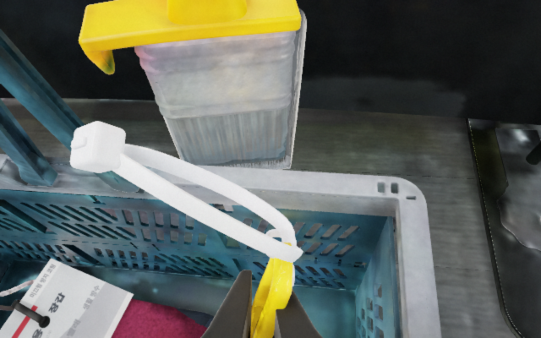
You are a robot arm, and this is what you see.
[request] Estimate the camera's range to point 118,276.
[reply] 282 mm.
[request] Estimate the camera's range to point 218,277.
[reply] 272 mm.
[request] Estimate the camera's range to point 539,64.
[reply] 273 mm.
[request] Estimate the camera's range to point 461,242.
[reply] 280 mm.
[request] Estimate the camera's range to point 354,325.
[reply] 249 mm.
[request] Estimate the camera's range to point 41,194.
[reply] 177 mm.
